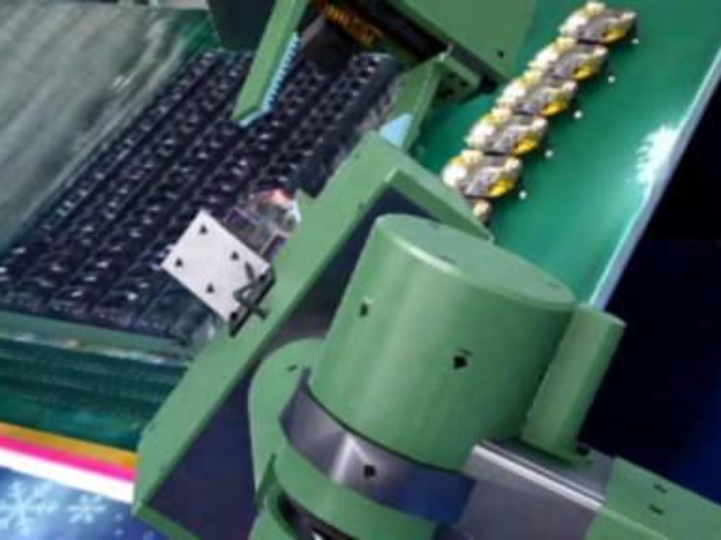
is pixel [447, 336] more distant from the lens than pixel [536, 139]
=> no
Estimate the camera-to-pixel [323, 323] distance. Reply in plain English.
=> Looks like 49.4 cm.
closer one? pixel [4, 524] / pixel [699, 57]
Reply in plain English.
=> I'd say pixel [4, 524].
